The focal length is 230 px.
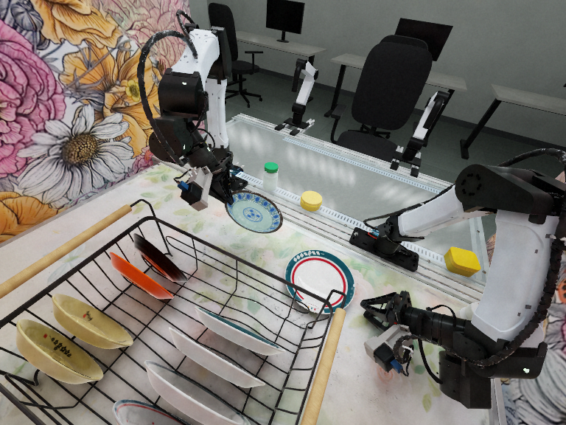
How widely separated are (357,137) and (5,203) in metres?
1.986

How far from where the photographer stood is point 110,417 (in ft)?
1.248

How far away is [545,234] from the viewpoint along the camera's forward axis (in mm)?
285

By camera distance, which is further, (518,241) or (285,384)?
(285,384)

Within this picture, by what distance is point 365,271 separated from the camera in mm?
638

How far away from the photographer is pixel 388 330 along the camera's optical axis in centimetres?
44.7

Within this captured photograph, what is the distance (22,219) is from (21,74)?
1.247 feet

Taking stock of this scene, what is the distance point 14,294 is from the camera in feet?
1.645

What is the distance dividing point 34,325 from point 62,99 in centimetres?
57.7

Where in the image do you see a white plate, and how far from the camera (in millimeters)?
(204, 358), 313 millimeters

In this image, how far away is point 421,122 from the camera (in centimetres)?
105.9

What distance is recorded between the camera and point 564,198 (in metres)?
0.269

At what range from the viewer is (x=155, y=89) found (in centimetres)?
83.9

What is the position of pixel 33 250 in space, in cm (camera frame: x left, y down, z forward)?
(62.6, 9.5, 58.1)

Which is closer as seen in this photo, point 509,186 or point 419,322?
point 509,186

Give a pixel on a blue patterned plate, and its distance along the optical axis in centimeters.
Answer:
(258,211), 60.1 centimeters

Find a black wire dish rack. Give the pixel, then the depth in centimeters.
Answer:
[318,395], 27.6 centimeters

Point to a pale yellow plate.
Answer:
(82, 316)

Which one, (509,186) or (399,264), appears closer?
(509,186)

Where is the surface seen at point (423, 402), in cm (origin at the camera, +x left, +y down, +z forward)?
(-26.6, 36.0, 43.9)

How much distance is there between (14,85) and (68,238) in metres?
0.377

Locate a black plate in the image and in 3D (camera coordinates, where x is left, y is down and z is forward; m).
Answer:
(145, 250), at (0.267, 0.074, 0.450)
